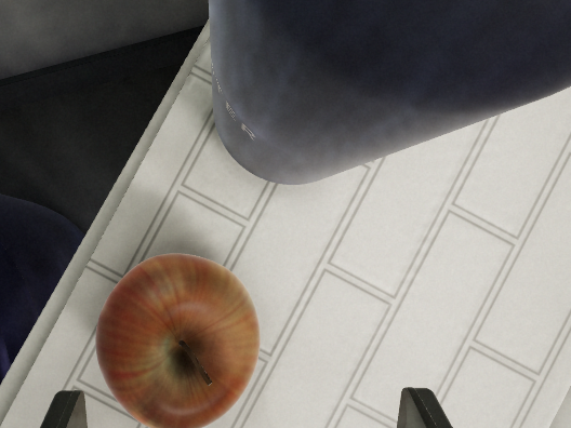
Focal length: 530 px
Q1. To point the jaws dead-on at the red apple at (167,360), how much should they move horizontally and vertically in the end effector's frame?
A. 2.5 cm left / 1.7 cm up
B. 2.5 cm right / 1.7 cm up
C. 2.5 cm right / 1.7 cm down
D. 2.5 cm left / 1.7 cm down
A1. D

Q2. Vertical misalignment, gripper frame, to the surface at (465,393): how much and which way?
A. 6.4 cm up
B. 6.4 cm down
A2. B

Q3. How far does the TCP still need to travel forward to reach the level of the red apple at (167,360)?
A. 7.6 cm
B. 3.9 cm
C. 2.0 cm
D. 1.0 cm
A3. B

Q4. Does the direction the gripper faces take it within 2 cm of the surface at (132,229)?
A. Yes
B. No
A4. B

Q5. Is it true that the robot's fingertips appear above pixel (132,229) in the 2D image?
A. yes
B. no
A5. B

